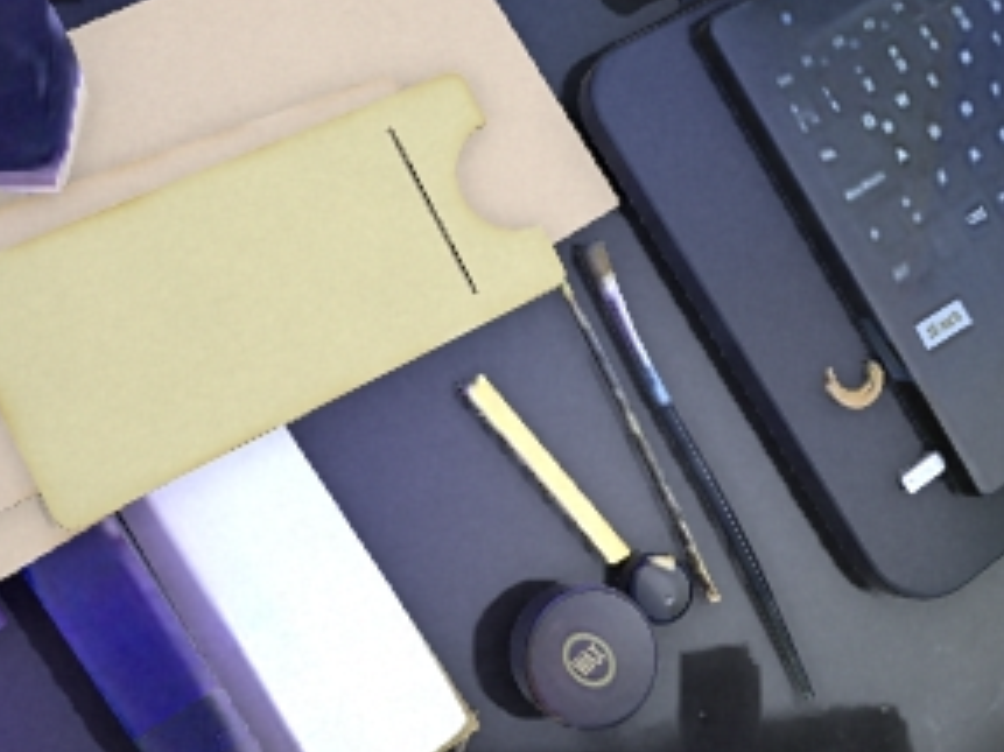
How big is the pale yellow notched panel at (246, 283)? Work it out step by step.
Real size: about 18.7 cm
Edges: (0, 407), (457, 178)
Size in the image = sqrt((457 - 0)^2 + (407 - 178)^2) = 511 px
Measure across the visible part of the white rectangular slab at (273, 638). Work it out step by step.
Real size: about 6.7 cm
Edges: (217, 675), (379, 570)
Size in the image = sqrt((379 - 217)^2 + (675 - 570)^2) = 193 px
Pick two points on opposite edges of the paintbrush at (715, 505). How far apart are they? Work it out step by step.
Real size: about 20.7 cm
Edges: (587, 244), (810, 698)
Size in the image = sqrt((810 - 587)^2 + (698 - 244)^2) = 506 px
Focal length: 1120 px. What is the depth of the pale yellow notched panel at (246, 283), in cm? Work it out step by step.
Distance from the camera = focal length * real size / size in the image = 1120 * 18.7 / 511 = 41.0 cm
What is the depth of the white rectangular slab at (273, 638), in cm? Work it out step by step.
Distance from the camera = focal length * real size / size in the image = 1120 * 6.7 / 193 = 38.9 cm
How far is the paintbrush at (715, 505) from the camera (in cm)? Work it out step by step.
Distance from the camera = focal length * real size / size in the image = 1120 * 20.7 / 506 = 45.8 cm
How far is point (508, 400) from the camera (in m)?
0.455
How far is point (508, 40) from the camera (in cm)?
47.5
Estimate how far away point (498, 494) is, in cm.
44.8
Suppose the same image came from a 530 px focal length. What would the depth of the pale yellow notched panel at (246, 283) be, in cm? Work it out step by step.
Distance from the camera = focal length * real size / size in the image = 530 * 18.7 / 511 = 19.4 cm
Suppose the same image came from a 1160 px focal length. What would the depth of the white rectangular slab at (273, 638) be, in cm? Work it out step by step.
Distance from the camera = focal length * real size / size in the image = 1160 * 6.7 / 193 = 40.3 cm
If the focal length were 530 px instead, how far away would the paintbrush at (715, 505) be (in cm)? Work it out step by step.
Distance from the camera = focal length * real size / size in the image = 530 * 20.7 / 506 = 21.7 cm
